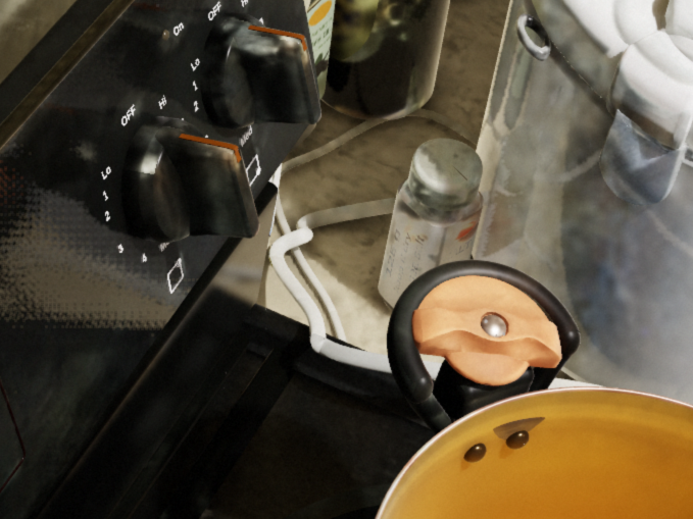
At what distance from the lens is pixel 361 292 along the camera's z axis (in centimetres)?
112.3

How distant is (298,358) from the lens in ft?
3.360

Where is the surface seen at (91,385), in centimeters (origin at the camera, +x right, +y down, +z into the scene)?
(-9.9, 4.9, 77.7)

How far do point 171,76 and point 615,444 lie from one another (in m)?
0.251

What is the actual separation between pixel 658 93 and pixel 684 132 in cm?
2.1

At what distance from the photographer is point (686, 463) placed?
86.8 cm

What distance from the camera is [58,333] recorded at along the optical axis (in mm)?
748

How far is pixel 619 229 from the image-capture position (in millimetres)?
976

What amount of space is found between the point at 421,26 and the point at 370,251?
0.136m

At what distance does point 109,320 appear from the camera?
781mm

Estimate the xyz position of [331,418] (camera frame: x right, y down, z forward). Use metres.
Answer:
(-0.008, 0.080, 1.007)

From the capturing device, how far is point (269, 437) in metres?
0.994

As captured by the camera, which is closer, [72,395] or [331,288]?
[72,395]

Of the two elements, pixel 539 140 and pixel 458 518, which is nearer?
pixel 458 518

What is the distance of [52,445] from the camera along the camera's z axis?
0.758 metres

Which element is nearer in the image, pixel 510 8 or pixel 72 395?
pixel 72 395

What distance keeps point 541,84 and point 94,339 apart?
306mm
